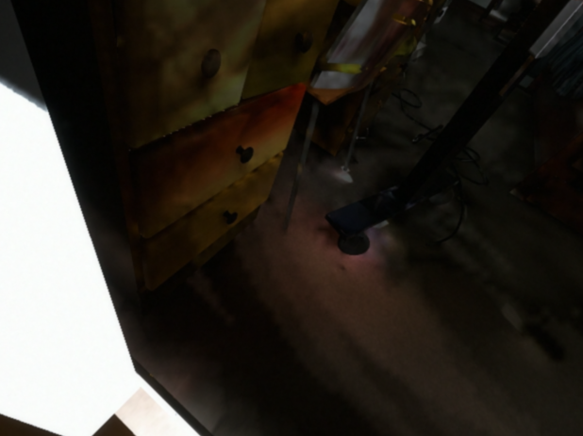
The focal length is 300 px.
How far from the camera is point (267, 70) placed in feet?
1.393

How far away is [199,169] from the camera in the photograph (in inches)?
16.35

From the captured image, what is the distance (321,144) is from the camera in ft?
3.886

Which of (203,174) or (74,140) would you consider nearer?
(74,140)

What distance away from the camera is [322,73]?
1.970ft

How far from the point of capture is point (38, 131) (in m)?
0.130

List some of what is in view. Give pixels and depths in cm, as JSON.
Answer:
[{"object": "chair", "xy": [372, 24], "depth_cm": 52.8}]

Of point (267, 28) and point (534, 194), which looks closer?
point (267, 28)

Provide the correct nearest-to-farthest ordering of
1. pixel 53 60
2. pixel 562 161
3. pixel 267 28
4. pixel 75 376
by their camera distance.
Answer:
1. pixel 53 60
2. pixel 75 376
3. pixel 267 28
4. pixel 562 161

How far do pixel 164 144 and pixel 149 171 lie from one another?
3.5 cm

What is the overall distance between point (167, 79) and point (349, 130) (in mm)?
902

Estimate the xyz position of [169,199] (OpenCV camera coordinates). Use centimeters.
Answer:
(-16.3, -2.5, 39.8)

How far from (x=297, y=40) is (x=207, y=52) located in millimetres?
187

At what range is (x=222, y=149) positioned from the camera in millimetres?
431

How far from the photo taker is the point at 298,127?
120.1cm

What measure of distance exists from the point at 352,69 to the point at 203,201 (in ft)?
1.335

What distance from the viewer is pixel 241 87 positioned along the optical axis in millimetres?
386

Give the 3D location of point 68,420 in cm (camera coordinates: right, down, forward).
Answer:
(-26.7, 24.2, 35.8)
